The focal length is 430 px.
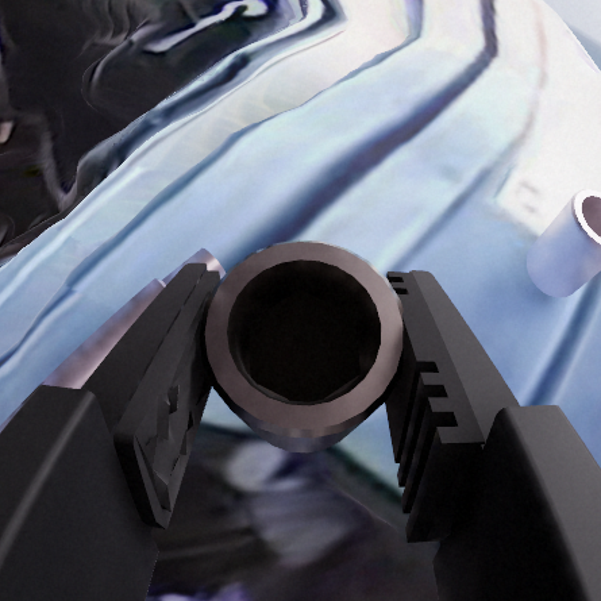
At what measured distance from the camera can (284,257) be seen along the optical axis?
0.180ft

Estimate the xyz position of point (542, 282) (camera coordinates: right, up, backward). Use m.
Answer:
(0.088, 0.007, -0.139)

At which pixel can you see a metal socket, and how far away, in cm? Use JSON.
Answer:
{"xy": [334, 330], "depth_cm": 5.9}

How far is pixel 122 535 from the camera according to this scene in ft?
0.11

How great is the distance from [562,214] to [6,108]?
0.40 metres

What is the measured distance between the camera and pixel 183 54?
0.805ft

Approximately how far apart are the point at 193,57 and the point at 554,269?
0.25 metres

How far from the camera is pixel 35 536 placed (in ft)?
0.07

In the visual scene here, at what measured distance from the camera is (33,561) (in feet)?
0.06

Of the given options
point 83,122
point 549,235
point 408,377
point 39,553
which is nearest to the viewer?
point 39,553

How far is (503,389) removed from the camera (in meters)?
0.04

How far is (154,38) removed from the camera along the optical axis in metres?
0.24

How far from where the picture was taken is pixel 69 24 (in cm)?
28.8

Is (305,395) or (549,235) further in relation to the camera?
(549,235)

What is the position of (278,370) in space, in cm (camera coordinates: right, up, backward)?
(-0.3, -0.9, -5.7)

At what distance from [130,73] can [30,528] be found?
0.955 feet

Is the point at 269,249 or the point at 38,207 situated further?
the point at 38,207

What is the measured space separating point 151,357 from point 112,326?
0.233 feet
